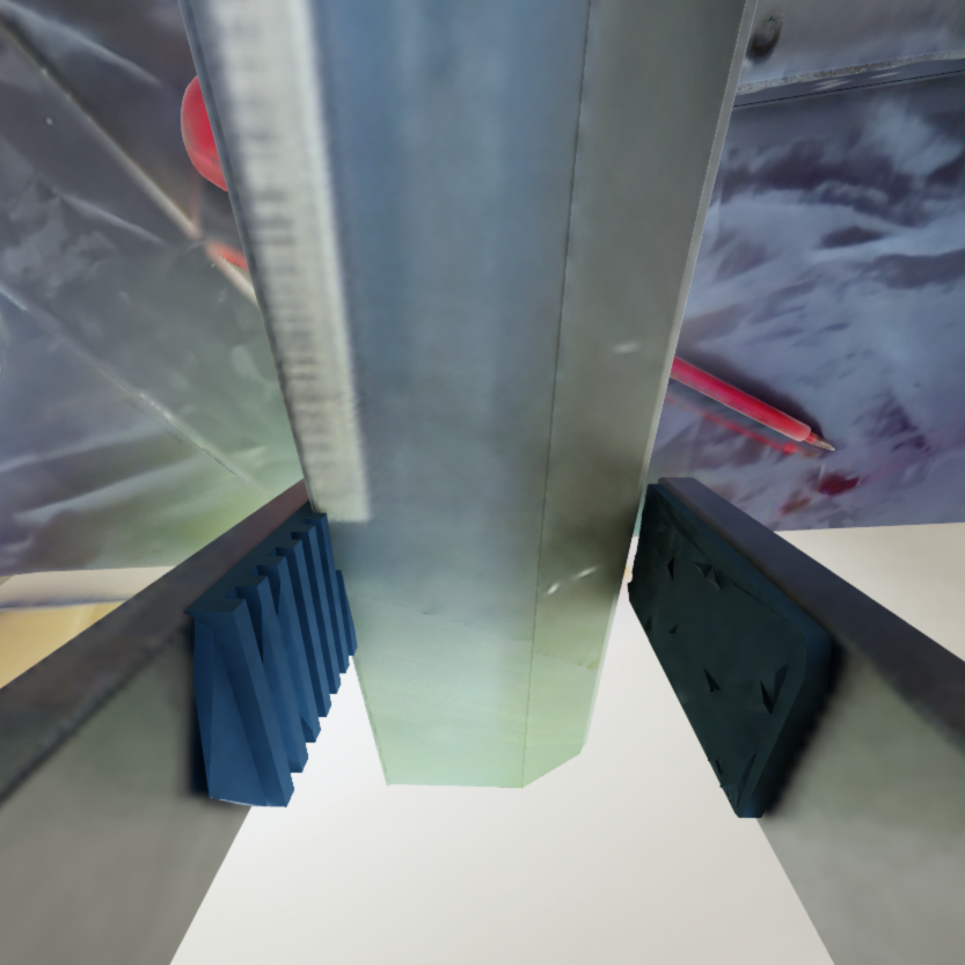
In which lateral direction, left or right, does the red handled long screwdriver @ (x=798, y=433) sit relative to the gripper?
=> right
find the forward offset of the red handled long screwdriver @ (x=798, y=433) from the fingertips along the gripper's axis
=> roughly 0.124 metres
